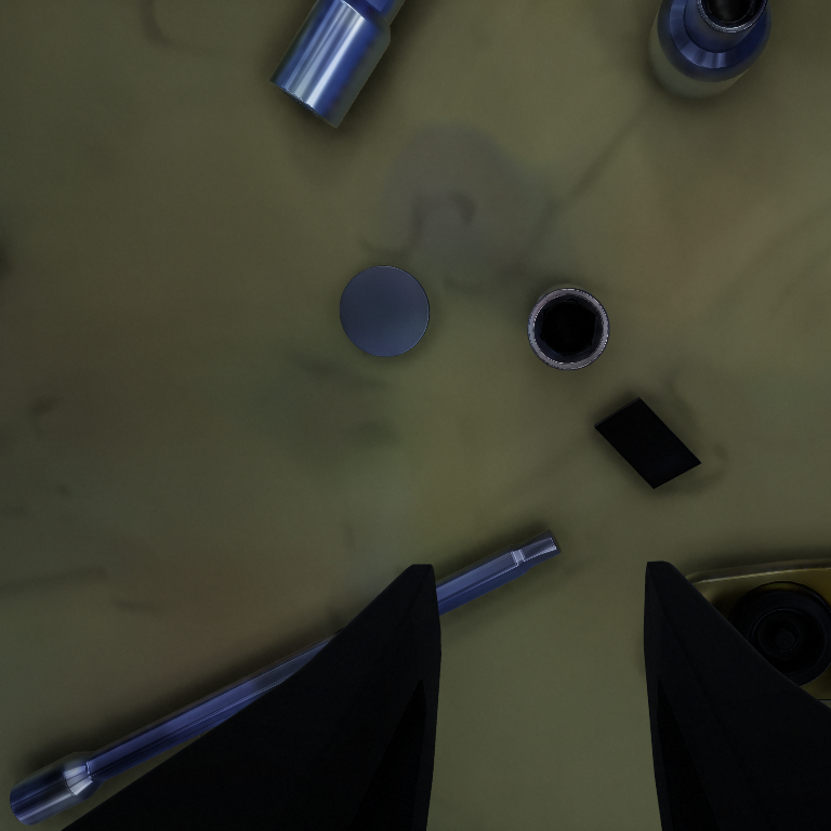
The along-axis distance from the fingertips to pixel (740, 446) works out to 89 millimetres.
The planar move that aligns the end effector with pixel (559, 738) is 6 millimetres to the right and 100 millimetres down.
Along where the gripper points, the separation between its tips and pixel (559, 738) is 64 millimetres.
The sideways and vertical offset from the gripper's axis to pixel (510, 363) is 7 millimetres to the left and 13 millimetres down.
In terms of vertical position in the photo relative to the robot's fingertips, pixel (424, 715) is further down.
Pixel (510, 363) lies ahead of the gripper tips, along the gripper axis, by 96 millimetres.
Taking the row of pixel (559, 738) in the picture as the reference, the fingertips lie above it.
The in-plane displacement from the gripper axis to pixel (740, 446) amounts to 46 millimetres to the right and 30 millimetres down.
